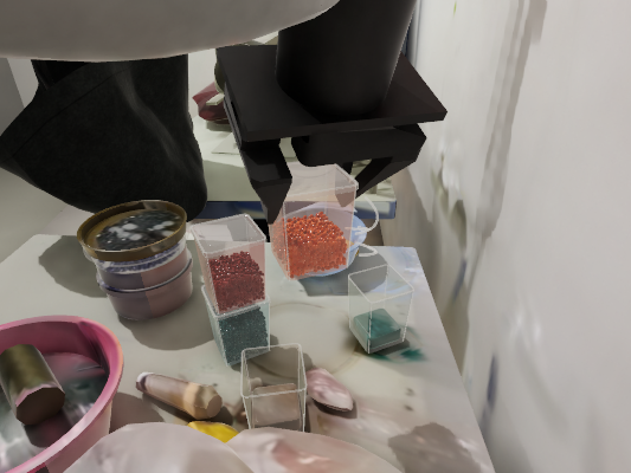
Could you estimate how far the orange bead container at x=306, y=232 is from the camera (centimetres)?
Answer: approximately 27.1 centimetres
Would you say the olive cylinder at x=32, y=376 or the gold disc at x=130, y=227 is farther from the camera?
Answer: the gold disc
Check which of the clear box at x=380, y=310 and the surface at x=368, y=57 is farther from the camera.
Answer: the clear box at x=380, y=310
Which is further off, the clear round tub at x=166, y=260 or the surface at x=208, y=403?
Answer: the clear round tub at x=166, y=260
